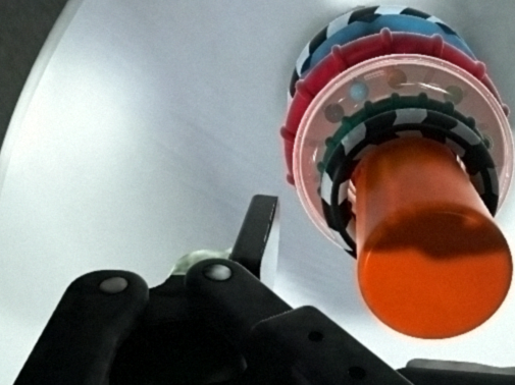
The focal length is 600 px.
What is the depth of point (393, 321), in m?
0.16
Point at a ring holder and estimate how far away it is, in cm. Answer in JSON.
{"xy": [413, 244], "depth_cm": 15.2}
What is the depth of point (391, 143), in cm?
20.4
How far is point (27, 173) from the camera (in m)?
0.36
